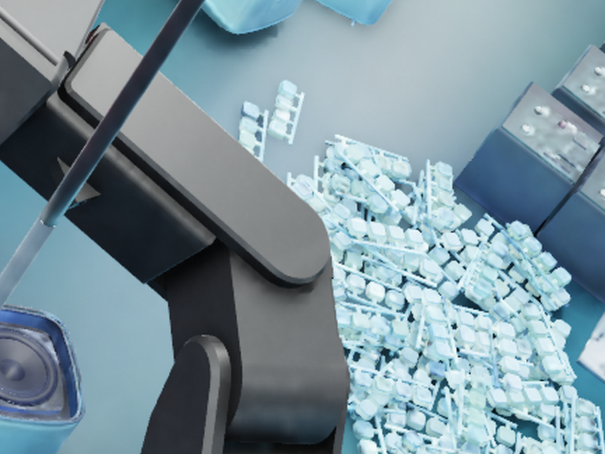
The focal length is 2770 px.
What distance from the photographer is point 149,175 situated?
1251 mm

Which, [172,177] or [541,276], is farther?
[541,276]

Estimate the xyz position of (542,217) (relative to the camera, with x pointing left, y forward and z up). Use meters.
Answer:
(-0.150, 1.736, 0.006)

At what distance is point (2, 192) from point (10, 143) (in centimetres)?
28.7

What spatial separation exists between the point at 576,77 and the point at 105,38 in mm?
597

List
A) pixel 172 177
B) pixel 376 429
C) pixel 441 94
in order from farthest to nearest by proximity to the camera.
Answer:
pixel 441 94, pixel 376 429, pixel 172 177

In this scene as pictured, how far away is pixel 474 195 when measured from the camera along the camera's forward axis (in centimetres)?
174.9

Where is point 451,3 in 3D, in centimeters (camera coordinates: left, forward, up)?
(-10.1, 187.8, 15.1)

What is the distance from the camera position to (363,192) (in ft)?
5.523

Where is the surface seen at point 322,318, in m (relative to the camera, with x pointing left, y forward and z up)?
(-0.009, 1.283, -0.042)

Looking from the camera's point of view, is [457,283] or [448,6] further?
[448,6]

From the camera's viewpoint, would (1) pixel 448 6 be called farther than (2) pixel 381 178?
Yes

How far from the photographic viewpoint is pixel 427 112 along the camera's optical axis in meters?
1.788

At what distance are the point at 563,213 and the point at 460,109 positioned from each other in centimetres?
12.2

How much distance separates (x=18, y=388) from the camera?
1.387m

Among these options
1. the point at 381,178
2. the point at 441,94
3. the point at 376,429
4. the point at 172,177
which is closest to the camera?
the point at 172,177

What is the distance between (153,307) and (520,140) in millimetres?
289

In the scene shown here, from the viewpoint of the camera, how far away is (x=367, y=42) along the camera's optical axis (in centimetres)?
180.4

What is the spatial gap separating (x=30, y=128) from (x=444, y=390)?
43.7 cm

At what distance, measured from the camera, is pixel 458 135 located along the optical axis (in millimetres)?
1788

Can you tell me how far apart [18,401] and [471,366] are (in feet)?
1.185

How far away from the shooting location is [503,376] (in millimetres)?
1642

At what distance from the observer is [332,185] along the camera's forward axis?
1679 millimetres
